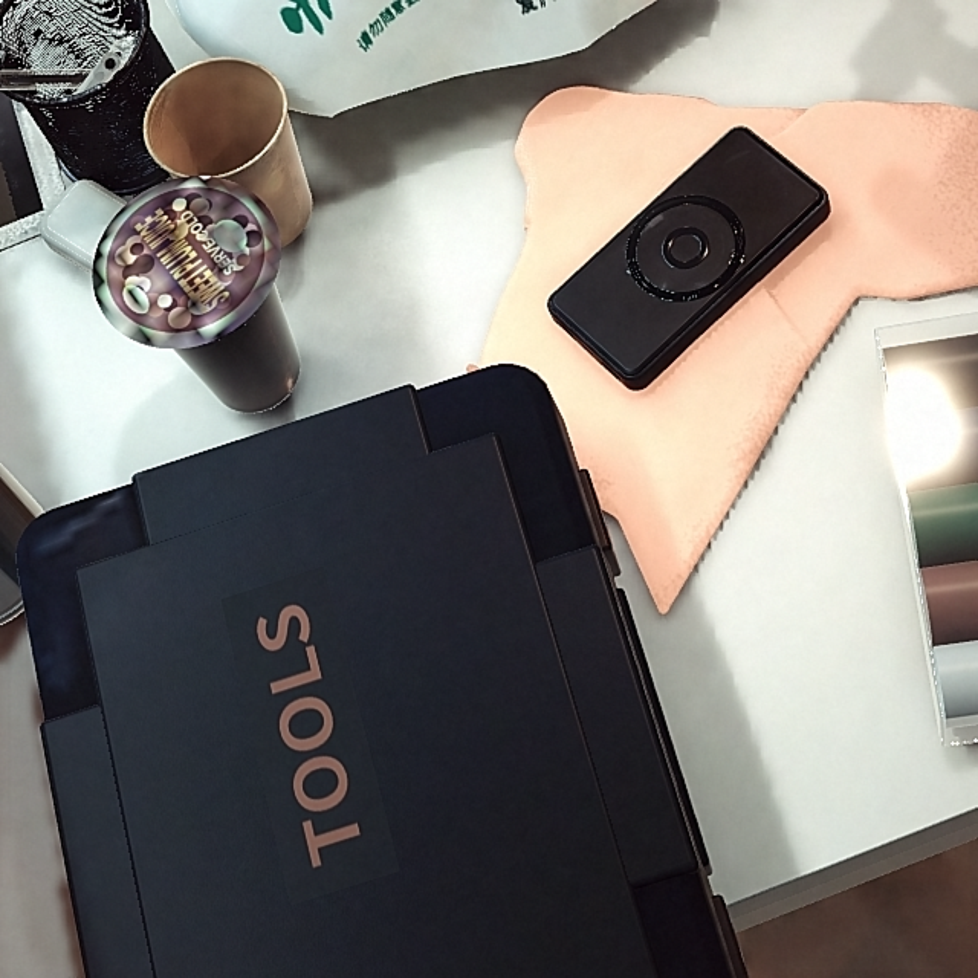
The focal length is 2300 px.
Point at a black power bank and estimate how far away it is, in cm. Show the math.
Pixel: (665, 266)
Edges: (586, 352), (790, 162)
Apparent size = sqrt((790 - 586)**2 + (352 - 162)**2) = 279 px
Real size ~ 14.3 cm
Distance from the camera = focal length * real size / apparent size = 2300 * 14.3 / 279 = 117.9 cm
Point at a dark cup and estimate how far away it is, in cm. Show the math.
Pixel: (208, 229)
Edges: (116, 214), (293, 336)
Apparent size = sqrt((293 - 116)**2 + (336 - 214)**2) = 215 px
Real size ~ 11.0 cm
Distance from the camera = focal length * real size / apparent size = 2300 * 11.0 / 215 = 117.7 cm
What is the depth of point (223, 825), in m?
1.014
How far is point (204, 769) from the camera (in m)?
1.027
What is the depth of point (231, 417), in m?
1.204
